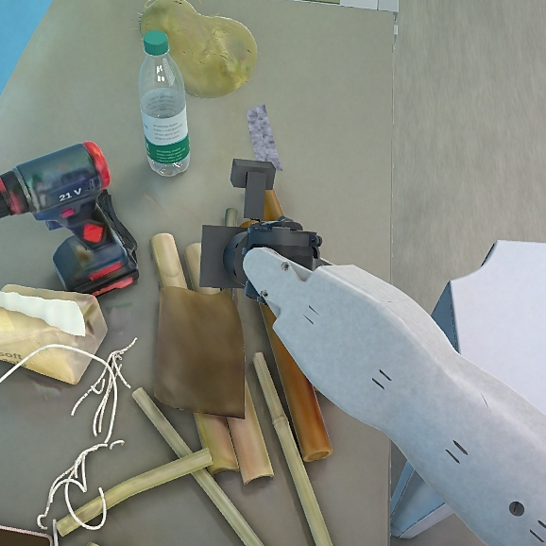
Q1. How far away from the viewer does the point at x=488, y=328 sit (meters)? Digits only.
A1. 1.120

Q2. Distance from camera: which is greater, the cleaver located at x=189, y=384 or the point at x=489, y=188?
A2. point at x=489, y=188

Q3. Camera distance of the clear water bottle located at x=175, y=142 (meters)? Digits only.
A3. 0.940

Q4. Measure the knotty pale bamboo stick located at x=309, y=505 to the cordless drill located at x=52, y=185, straight line. [meters] Digits only.
A4. 0.433

Q5. If I'm looking through this camera, how far away is the cordless drill located at x=52, y=185 (meters)? Digits only.
A5. 0.704

